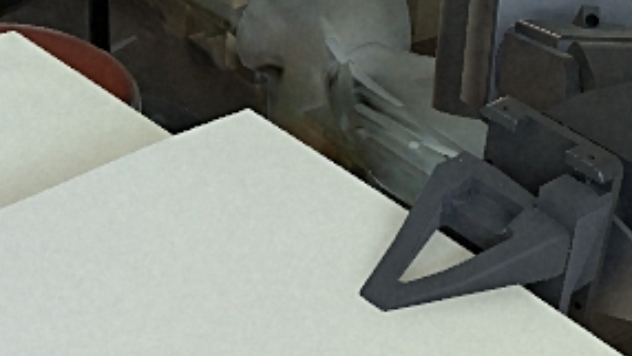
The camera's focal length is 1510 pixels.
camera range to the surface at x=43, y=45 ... 1.984 m
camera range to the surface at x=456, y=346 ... 0.546 m
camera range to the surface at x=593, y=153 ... 0.585 m
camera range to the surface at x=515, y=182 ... 0.624 m
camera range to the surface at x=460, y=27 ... 0.946 m
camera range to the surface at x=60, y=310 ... 0.550 m
